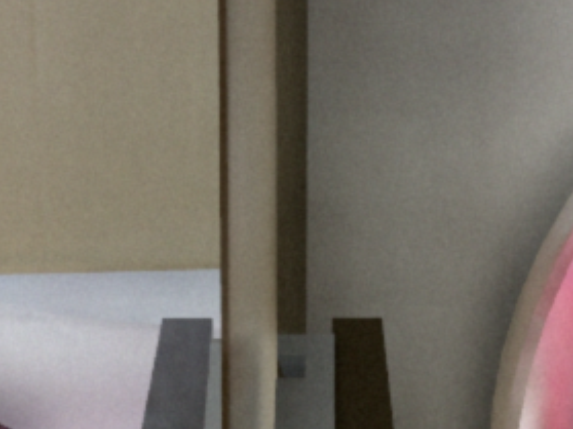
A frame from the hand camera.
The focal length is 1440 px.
Is it point (113,33) or point (315,249) that's closer to the camera? Return JSON.
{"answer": "point (315,249)"}
Need depth of point (555,165) from the camera. Give it in inches. Return JSON.
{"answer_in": 5.3}
At what distance from the camera does point (526,83) appear, in inches? Return JSON.
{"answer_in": 5.3}
If I'm looking through this camera, how far away is point (298,323), in inches? Return JSON.
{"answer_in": 5.6}
Estimate the distance from the camera to point (442,421). Give it in inches. Return JSON.
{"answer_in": 5.5}
